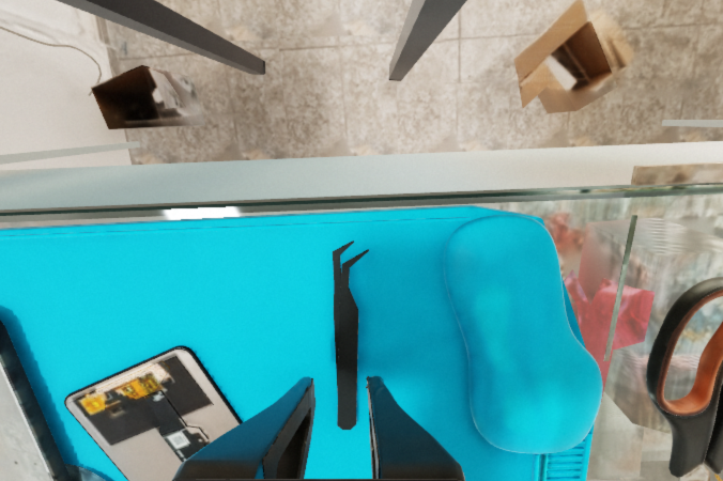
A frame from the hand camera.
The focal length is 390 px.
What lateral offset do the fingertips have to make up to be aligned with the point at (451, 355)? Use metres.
0.050 m right
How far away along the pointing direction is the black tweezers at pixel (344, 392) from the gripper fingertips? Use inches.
0.7 in
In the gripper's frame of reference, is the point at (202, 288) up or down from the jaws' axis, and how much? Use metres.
0.036 m up
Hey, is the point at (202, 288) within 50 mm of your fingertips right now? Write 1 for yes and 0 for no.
0
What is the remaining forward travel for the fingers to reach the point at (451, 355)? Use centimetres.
2.2 cm
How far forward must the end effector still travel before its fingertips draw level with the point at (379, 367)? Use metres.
0.022 m
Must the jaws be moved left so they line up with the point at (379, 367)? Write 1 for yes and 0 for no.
0
